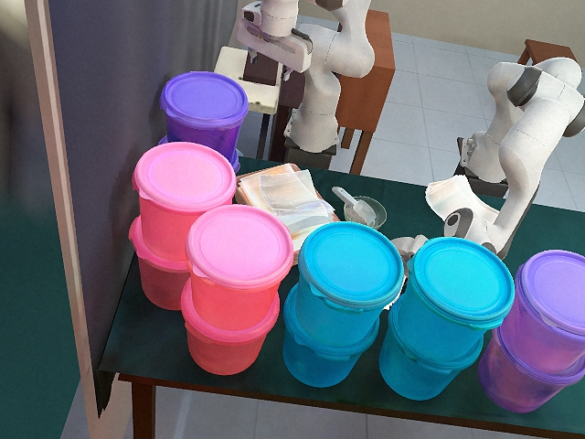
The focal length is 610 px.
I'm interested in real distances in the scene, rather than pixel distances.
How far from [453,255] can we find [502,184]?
88.8 cm

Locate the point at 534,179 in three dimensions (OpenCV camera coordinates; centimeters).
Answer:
(57.9, -9.5, 145.0)

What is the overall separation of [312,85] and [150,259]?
790mm

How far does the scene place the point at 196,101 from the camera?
1.465m

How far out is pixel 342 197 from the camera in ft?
5.704

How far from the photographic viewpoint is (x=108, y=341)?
139.2cm

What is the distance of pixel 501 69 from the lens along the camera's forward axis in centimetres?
179.0

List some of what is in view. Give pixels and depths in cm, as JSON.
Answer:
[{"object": "purple plasticware", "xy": [560, 379], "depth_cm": 128.5}, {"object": "pink lid", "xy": [202, 185], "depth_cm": 126.3}, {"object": "pink tub", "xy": [224, 304], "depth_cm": 116.9}]

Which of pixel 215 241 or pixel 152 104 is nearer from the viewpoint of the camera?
pixel 215 241

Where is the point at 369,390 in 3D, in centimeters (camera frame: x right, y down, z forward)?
(18.1, 39.9, 141.7)

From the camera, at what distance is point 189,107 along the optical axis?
56.93 inches

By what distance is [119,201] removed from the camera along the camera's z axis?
4.287 ft

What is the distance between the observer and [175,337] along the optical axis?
4.689 feet

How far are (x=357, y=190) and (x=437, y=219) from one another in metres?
0.258

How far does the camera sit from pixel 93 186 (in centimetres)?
109.8

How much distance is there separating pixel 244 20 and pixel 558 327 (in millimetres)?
964

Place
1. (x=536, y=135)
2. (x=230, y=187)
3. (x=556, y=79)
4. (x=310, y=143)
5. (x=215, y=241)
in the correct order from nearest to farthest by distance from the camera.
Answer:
(x=215, y=241)
(x=230, y=187)
(x=536, y=135)
(x=556, y=79)
(x=310, y=143)

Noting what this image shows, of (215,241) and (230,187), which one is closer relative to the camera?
(215,241)
